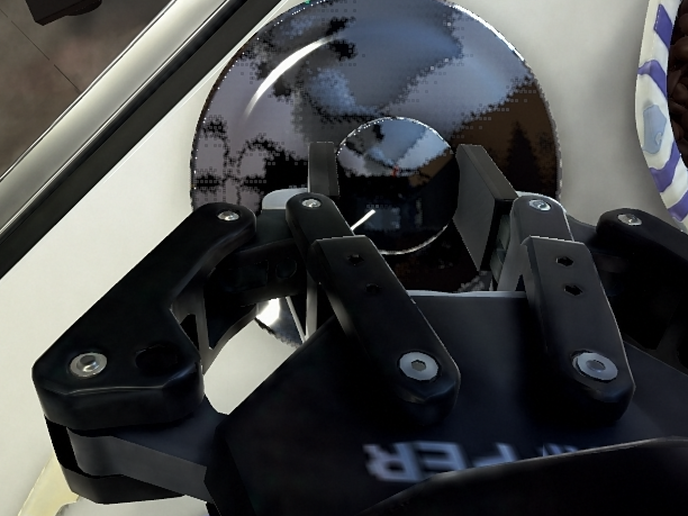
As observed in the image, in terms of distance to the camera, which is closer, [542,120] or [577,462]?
[577,462]

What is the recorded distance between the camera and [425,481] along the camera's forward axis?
4.9cm

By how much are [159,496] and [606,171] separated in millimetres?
201

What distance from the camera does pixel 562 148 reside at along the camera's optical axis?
8.56 inches

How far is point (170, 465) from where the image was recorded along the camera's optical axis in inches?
3.10

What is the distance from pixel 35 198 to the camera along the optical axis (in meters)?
0.255

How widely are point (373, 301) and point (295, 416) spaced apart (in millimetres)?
23

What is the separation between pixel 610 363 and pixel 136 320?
72 millimetres

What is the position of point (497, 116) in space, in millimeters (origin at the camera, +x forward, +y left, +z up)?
(188, -51, 48)

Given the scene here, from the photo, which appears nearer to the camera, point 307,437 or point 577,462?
point 577,462

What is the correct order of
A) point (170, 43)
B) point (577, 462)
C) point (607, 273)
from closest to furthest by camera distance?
1. point (577, 462)
2. point (607, 273)
3. point (170, 43)

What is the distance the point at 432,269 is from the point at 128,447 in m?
0.131

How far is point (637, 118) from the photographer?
7.07 inches

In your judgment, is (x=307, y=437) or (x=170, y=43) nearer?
(x=307, y=437)

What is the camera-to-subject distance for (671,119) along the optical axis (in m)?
0.206

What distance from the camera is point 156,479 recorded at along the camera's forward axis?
8.2cm

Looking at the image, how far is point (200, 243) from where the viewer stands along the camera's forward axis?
107 mm

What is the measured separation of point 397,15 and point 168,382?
0.486 feet

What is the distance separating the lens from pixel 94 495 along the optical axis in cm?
8.7

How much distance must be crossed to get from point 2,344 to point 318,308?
0.577 feet

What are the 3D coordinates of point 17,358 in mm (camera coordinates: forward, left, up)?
(218, 133, -41)

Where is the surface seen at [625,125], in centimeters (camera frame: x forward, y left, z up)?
(21.7, -10.8, 5.1)

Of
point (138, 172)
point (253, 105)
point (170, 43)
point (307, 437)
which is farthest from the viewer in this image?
point (170, 43)
